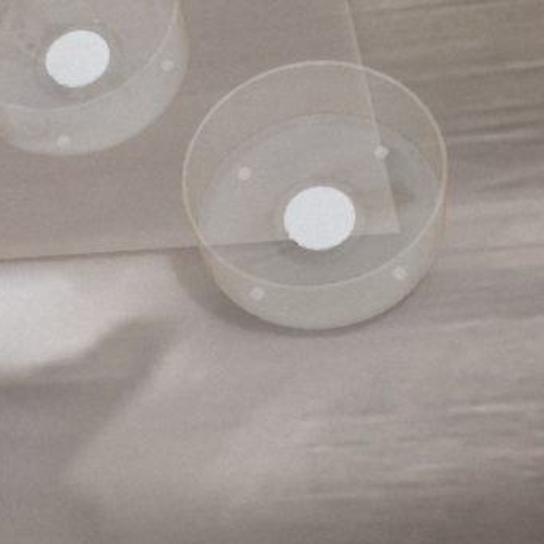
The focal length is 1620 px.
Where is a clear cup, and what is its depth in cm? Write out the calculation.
Pixel: (321, 214)
Edge pixels: (314, 60), (314, 329)
Apparent span = 329 − 60 = 269 px
True span ≈ 4.0 cm
Distance = focal length × true span / apparent span = 1620 × 4.0 / 269 = 24.1 cm
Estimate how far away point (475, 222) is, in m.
0.236
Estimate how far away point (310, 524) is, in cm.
22.3
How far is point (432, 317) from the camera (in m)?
0.231
